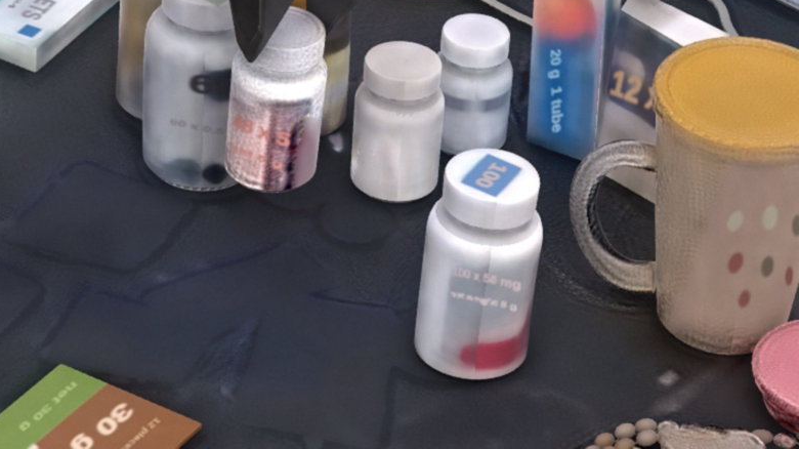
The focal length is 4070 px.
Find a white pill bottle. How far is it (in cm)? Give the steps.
Location: (488, 336)
Edges: (420, 283), (532, 298)
Apparent size = sqrt((532 - 420)^2 + (298 - 283)^2) = 113 px
Actual size ≈ 4.9 cm
Distance from the camera = focal length * actual size / apparent size = 4070 * 4.9 / 113 = 176.5 cm
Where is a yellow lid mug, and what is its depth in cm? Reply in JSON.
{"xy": [729, 239], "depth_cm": 174.5}
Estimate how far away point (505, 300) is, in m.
1.743
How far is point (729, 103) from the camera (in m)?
1.738
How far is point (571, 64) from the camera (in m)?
1.883
